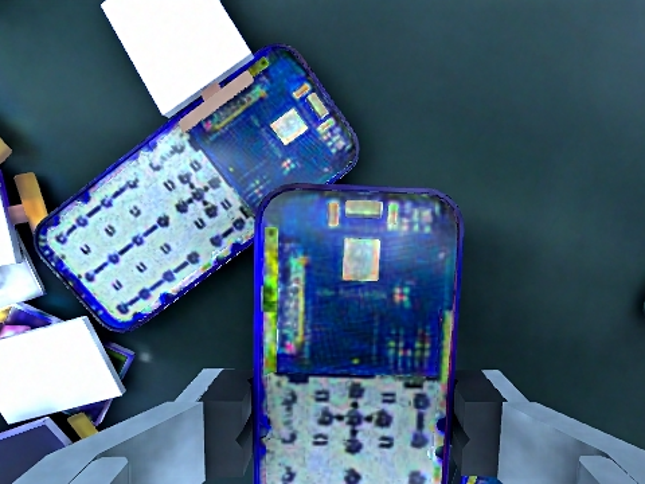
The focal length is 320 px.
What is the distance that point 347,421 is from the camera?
3.07 inches

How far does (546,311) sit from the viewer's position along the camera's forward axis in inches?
4.74

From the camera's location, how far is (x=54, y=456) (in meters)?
0.055

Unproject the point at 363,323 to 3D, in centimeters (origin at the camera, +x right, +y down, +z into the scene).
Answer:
(1.0, 1.9, 7.5)

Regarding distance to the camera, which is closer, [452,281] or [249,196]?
[452,281]

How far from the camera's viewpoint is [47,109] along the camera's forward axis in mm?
125

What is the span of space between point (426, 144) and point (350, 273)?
2.72 inches

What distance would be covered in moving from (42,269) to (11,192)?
1.17 inches

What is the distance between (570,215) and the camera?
11.5 cm

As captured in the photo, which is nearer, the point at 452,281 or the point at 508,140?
the point at 452,281

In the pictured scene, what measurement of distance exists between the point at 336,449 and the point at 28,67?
16.1 centimetres

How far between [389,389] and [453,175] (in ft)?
0.265

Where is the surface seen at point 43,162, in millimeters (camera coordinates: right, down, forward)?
(-100, -29, 128)

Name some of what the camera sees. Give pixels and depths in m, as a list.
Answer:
- loose screen (69,358): 0.129 m
- phone circuit board (355,256): 0.074 m

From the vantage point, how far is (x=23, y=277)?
132mm

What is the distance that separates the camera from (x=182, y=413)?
2.64 inches

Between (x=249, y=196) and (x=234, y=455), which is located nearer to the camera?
(x=234, y=455)

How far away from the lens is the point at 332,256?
75 mm
